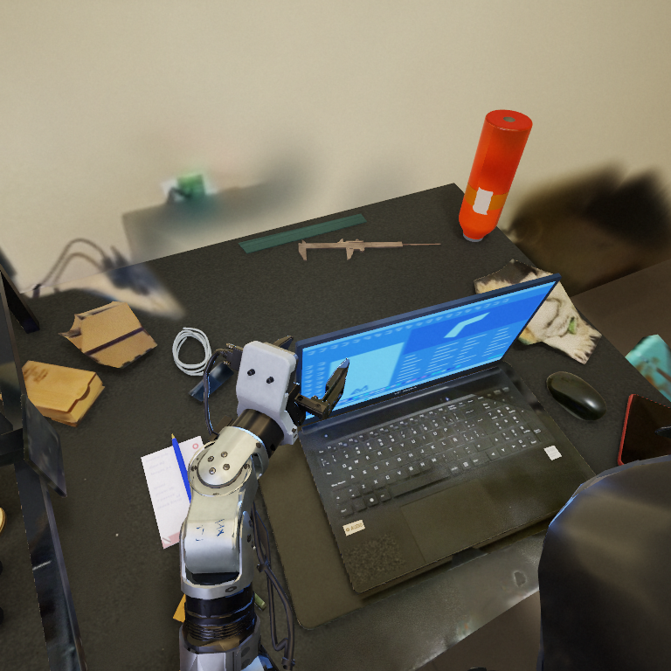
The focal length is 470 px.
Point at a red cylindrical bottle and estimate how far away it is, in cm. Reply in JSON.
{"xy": [488, 201], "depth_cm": 94.4}
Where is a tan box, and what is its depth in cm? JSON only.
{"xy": [94, 333], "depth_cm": 76.8}
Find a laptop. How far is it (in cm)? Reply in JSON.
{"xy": [453, 473], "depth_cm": 64.5}
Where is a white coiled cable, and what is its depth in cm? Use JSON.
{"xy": [177, 363], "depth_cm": 77.1}
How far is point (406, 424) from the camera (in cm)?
69.5
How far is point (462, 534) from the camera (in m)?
0.59
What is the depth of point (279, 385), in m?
0.42
